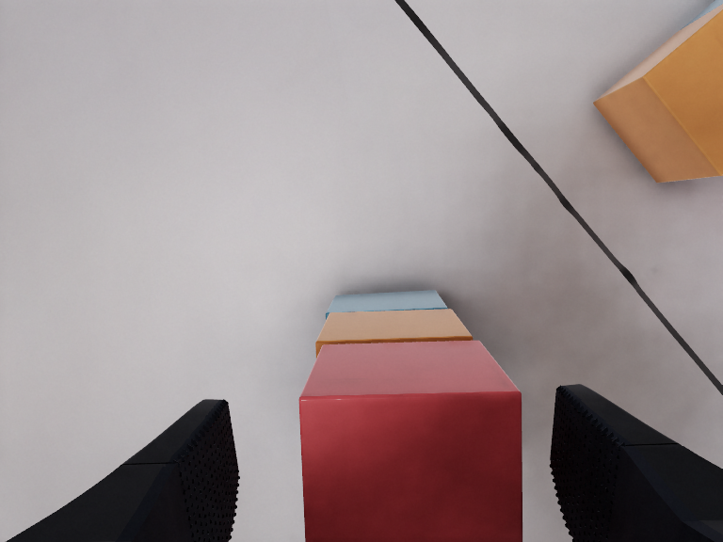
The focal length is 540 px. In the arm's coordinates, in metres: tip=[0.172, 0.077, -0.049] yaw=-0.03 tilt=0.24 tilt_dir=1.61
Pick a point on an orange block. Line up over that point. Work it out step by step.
Orange block: pixel (428, 326)
Going straight down, the gripper lands at: (391, 397)
Error right in the image ≈ 0.011 m
Error up in the image ≈ 0.014 m
Image right, in the arm's axes = (cos(yaw), sin(yaw)) = (cos(-0.03), sin(-0.03)) = (1.000, -0.030)
Image up, in the arm's axes = (-sin(yaw), cos(yaw)) = (0.030, 1.000)
Move = error right × image right + error up × image up = 0.011 × (1.000, -0.030) + 0.014 × (0.030, 1.000) = (0.011, 0.014) m
New position = tip + move = (0.172, 0.077) + (0.011, 0.014) = (0.183, 0.091) m
Length of the move = √(0.011² + 0.014²) = 0.018 m
Lined up before moving (within 0.02 m)? 0.018 < 0.02, so yes
